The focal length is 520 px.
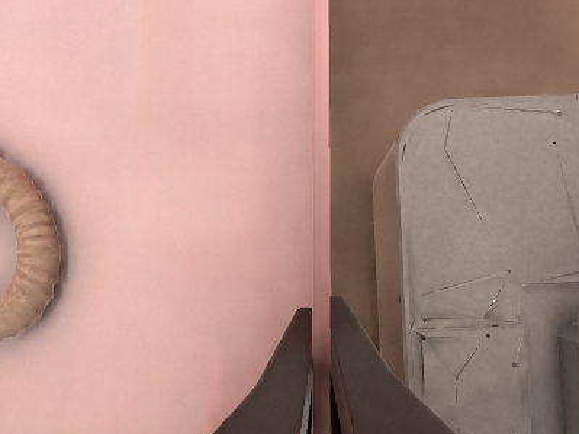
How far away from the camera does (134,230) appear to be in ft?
0.696

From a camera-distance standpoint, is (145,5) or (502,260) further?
(502,260)

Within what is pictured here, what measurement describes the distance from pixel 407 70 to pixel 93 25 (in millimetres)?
537

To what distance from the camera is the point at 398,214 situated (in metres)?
0.423

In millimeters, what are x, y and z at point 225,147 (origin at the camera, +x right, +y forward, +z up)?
(-26, 213, 28)

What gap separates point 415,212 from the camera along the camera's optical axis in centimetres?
42.1

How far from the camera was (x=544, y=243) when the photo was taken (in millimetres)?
412

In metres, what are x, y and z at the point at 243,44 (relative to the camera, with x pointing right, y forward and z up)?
(-0.019, 0.217, 0.071)

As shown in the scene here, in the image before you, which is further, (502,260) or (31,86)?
(502,260)

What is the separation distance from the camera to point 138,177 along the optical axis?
214 mm

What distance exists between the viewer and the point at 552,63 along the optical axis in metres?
0.679

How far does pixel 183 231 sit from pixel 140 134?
44mm

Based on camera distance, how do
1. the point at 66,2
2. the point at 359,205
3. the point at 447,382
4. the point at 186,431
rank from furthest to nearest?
the point at 359,205 → the point at 447,382 → the point at 66,2 → the point at 186,431

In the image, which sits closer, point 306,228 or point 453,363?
point 306,228

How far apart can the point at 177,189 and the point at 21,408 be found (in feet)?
0.349

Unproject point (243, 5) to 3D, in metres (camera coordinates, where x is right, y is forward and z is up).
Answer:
(-0.019, 0.218, 0.087)

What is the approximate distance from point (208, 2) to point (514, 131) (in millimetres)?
298

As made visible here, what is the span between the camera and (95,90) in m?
0.219

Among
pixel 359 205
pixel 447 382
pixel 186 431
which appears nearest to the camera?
pixel 186 431

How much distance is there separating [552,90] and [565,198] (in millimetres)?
326

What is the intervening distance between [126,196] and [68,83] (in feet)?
0.176

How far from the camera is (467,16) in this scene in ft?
2.268

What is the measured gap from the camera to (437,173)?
1.390ft
